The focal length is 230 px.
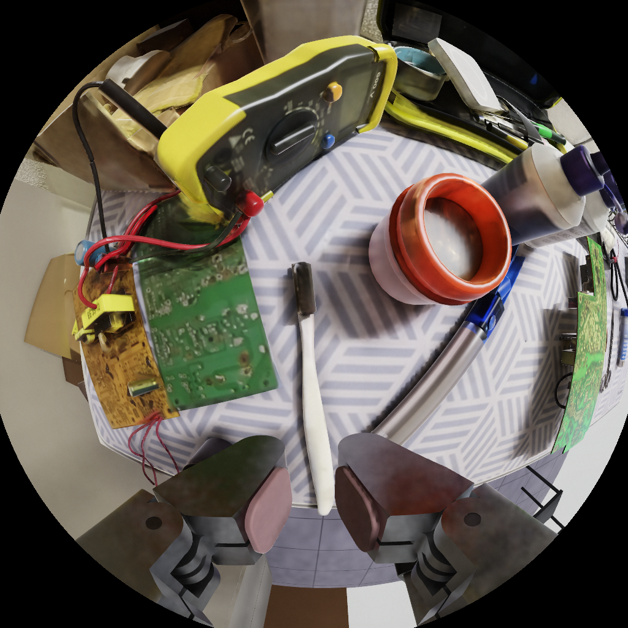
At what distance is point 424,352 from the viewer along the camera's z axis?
14.1 cm

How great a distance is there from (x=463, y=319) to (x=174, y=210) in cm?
22.8

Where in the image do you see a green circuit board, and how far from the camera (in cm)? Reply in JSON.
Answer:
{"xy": [565, 359], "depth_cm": 12.9}

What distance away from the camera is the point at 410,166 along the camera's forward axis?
13.7 centimetres

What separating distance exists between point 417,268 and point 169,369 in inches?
6.67

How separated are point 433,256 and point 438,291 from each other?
0.053 feet

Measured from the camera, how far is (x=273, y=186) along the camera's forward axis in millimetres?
135

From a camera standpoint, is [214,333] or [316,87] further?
[214,333]

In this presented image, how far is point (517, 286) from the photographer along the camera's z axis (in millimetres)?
136

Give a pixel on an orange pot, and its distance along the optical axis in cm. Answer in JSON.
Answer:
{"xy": [420, 253], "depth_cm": 7.8}

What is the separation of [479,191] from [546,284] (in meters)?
0.163

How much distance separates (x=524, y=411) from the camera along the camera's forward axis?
0.458ft

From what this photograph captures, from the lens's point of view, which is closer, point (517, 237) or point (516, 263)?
point (517, 237)

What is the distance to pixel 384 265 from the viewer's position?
113 millimetres

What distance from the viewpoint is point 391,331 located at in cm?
14.2

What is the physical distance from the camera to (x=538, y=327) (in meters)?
0.137

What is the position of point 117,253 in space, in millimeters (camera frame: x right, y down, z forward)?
(-139, -43, 114)

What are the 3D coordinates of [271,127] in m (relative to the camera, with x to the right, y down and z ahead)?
(-0.020, -0.090, 0.082)

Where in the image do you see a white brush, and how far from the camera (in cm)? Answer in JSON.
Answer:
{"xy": [314, 409], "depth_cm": 13.2}

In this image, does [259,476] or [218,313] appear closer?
[259,476]
